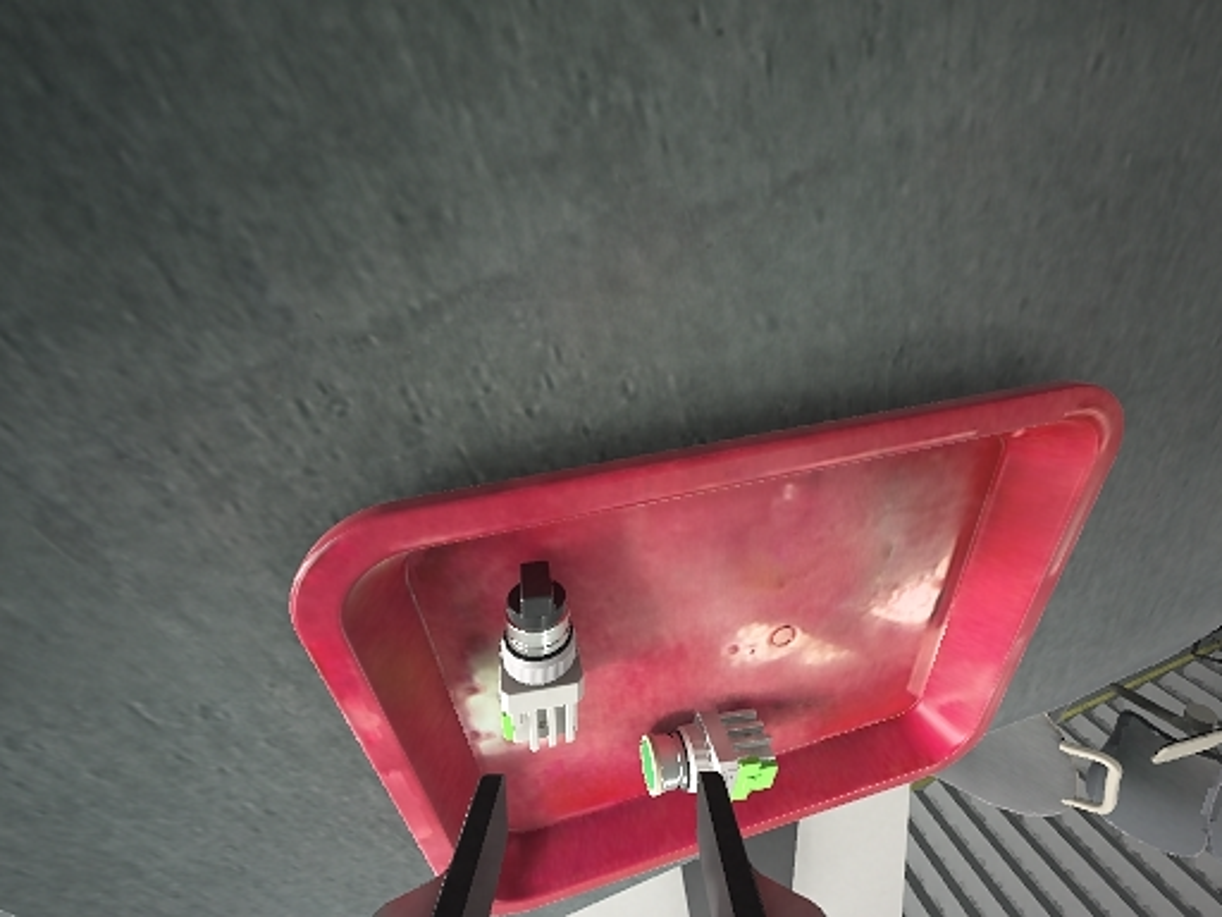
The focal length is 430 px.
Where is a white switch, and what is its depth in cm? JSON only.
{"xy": [531, 617], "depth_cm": 14.7}
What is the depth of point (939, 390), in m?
0.181
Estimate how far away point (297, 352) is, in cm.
12.5
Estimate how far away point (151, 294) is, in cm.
11.2
